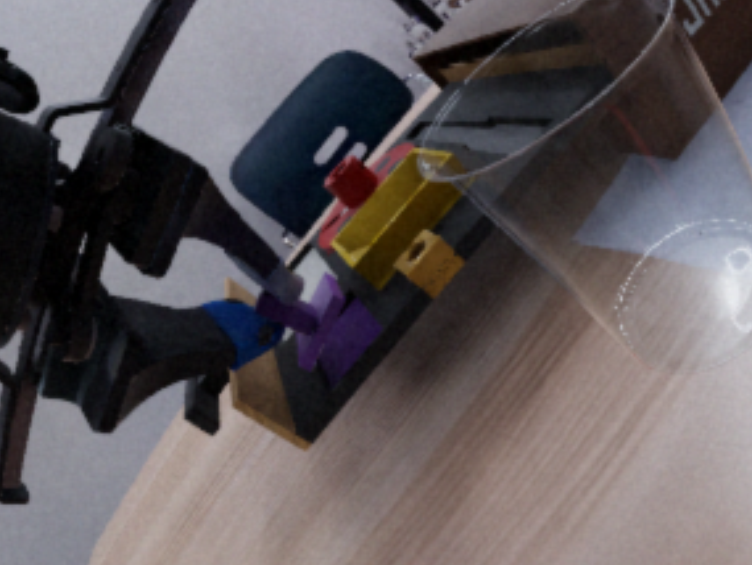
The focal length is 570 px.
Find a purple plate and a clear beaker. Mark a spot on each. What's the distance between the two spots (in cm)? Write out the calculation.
Purple plate: at (312, 326), depth ≈ 19.4 cm
Clear beaker: at (676, 241), depth ≈ 11.8 cm
Gap across the image ≈ 9.9 cm
Depth gap = 19.4 - 11.8 = 7.6 cm
Straight-line distance = sqrt(gap across the image^2 + depth gap^2) = sqrt(9.9^2 + 7.6^2) = 12.5 cm
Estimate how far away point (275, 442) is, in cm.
33.2
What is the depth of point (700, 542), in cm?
12.5
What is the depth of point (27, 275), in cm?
9.8
